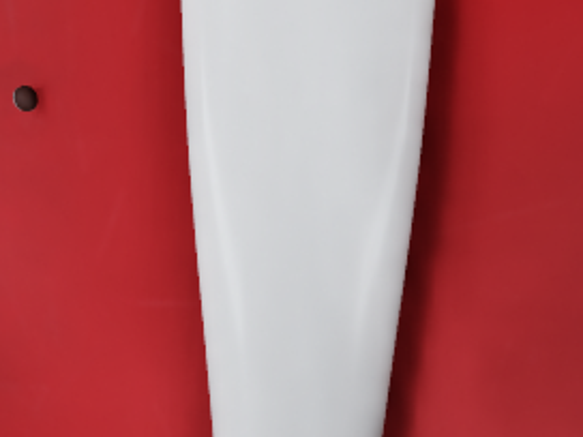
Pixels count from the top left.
Seen from the camera, point (316, 371) lies at a depth of 3.4in.
In this image, the depth of point (234, 202) is roughly 3.3in.
From the lens, point (354, 99) is about 3.2in away.
The photo places point (412, 339) at a depth of 3.8in.
The scene depth at point (121, 303) is 3.7in.
Point (451, 80) appears at a camera distance of 3.5in.
The depth of point (361, 384) is 3.5in.
The direct distance between point (234, 202) and point (316, 371) works out to 0.7in.
